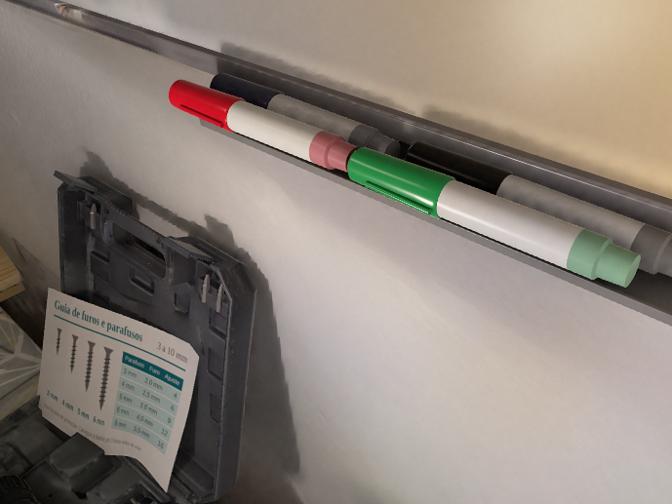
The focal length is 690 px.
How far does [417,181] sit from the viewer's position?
0.287 metres

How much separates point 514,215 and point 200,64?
237mm

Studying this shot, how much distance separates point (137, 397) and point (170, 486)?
88 millimetres

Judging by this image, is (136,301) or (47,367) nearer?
(136,301)

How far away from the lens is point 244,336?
21.05 inches

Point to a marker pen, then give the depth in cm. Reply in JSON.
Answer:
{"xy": [221, 108], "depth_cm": 35.9}

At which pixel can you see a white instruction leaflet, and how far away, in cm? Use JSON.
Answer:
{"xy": [134, 390], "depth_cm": 64.8}

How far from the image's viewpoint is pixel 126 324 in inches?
25.50

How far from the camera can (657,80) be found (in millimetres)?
237

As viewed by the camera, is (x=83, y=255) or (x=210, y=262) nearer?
(x=210, y=262)

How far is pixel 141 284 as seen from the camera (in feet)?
2.103

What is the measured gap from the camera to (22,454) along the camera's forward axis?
0.698 m

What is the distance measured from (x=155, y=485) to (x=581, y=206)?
505 mm

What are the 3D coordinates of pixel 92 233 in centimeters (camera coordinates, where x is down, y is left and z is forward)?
(-1.8, 24.0, 68.2)

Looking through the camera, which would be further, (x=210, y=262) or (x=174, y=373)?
(x=174, y=373)

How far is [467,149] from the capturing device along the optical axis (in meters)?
0.306

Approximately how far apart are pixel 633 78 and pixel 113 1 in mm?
349

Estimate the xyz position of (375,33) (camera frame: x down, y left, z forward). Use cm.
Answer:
(-10.0, -1.8, 31.6)

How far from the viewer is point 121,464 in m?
0.659
